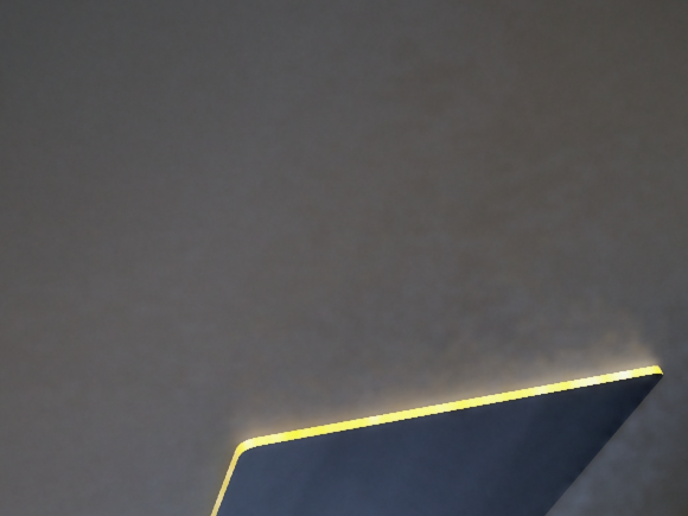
From the camera's viewpoint, is the surface at (542,26) closer in than the surface at (448,316)?
1) No 2) Yes

2

Relative to the camera, is the surface at (6,121) farther off than the surface at (464,393)?
1) Yes 2) No

2

Depth to the surface at (113,186), please.
1) 0.184 meters 2) 0.443 meters 3) 0.118 meters 4) 0.285 meters

1

Could you work out the distance between the surface at (448,316) and the surface at (82,273)?
1) 0.084 meters 2) 0.031 meters 3) 0.051 meters

1

Need depth of the surface at (82,273) from the camera.
1) 0.199 meters 2) 0.106 meters 3) 0.056 meters

1

Can you tell if the surface at (253,234) is more than 0.45 meters away from the camera?
1) No 2) Yes

1

